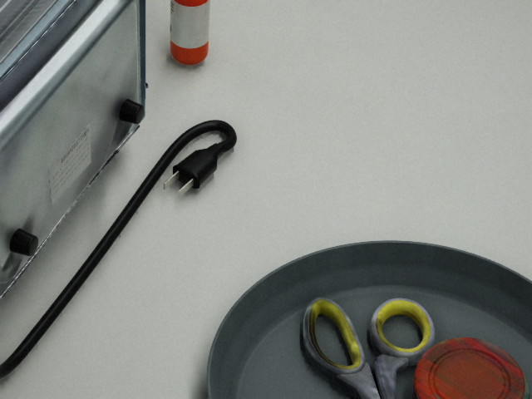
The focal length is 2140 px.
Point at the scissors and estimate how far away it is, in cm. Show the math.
Location: (349, 381)
Edges: (311, 362), (360, 343)
Span in pixels = sqrt((360 - 311)^2 + (362 - 343)^2) = 53 px
Actual span ≈ 3.4 cm
Distance = focal length * actual span / span in pixels = 2140 * 3.4 / 53 = 137.3 cm
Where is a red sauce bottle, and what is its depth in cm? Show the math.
Location: (185, 46)
Edges: (169, 32), (209, 32)
Span in pixels = 209 - 169 = 40 px
Actual span ≈ 2.9 cm
Distance = focal length * actual span / span in pixels = 2140 * 2.9 / 40 = 155.2 cm
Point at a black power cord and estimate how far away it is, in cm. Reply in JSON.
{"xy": [187, 169], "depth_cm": 148.1}
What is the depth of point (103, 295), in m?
1.413
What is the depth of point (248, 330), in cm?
138.0
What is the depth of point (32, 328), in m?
1.388
